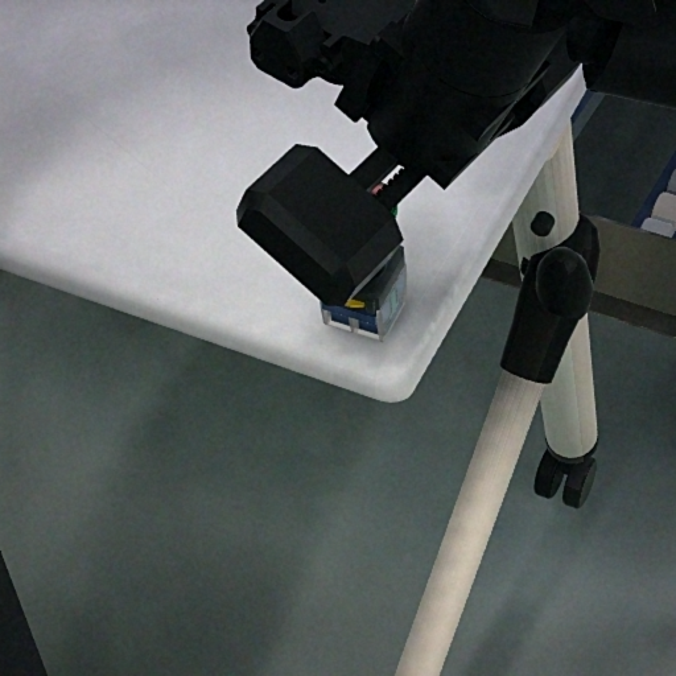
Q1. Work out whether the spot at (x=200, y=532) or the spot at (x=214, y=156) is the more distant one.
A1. The spot at (x=200, y=532).

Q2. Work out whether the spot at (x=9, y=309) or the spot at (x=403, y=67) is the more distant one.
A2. The spot at (x=9, y=309).

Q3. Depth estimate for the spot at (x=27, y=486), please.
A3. About 1.87 m.

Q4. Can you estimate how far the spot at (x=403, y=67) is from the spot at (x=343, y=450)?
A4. About 1.15 m.

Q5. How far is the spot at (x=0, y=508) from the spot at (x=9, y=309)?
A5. About 0.27 m.

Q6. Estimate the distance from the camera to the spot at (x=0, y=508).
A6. About 1.85 m.

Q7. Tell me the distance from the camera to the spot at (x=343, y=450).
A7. About 1.87 m.

